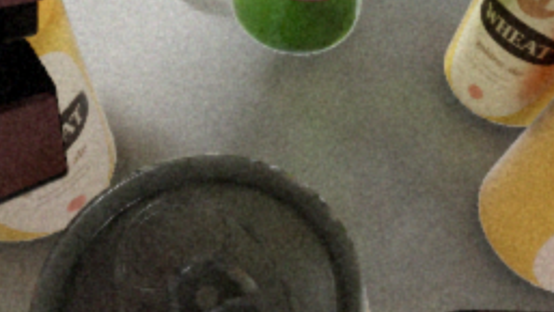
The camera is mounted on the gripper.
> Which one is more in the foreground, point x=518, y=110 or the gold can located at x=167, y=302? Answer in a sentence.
Pretty sure it's the gold can located at x=167, y=302.
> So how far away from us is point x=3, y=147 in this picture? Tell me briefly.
Roughly 9.3 cm from the viewpoint.
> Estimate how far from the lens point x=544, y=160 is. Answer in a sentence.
It's 16.6 cm away.
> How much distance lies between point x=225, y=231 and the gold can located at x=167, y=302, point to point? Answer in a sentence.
I get 1.6 cm.
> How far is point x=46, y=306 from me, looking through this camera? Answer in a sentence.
Its depth is about 8.4 cm.
